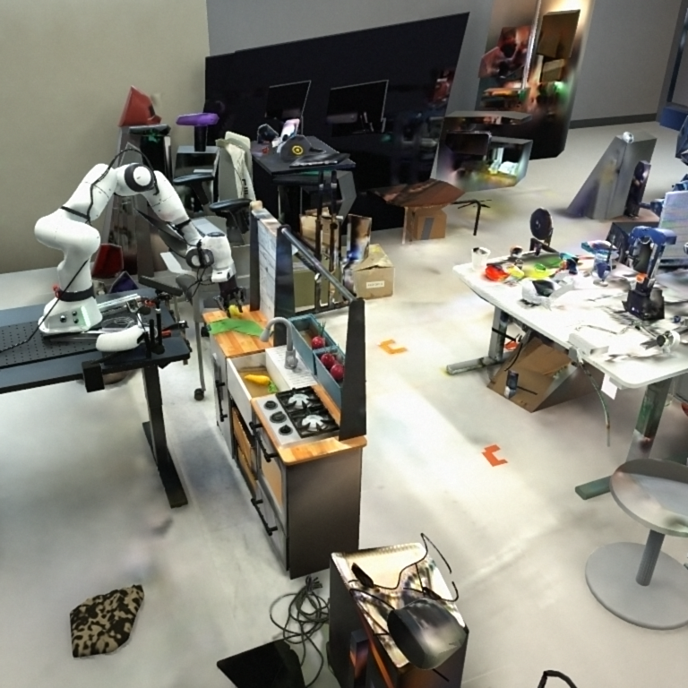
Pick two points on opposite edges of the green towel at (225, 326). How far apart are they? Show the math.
Actual size ≈ 23.5 cm
Opposite edges: (206, 325), (261, 328)
Size in pixels = √((261 - 206)² + (328 - 325)²) = 55 px
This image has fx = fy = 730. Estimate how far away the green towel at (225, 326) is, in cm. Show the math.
Depth = focal length · actual size / size in pixels = 730 · 23.5 / 55 = 311.9 cm
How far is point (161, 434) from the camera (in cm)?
308.4
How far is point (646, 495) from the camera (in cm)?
242.6
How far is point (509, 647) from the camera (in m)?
2.422
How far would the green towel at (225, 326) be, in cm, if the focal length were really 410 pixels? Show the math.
Depth = focal length · actual size / size in pixels = 410 · 23.5 / 55 = 175.2 cm
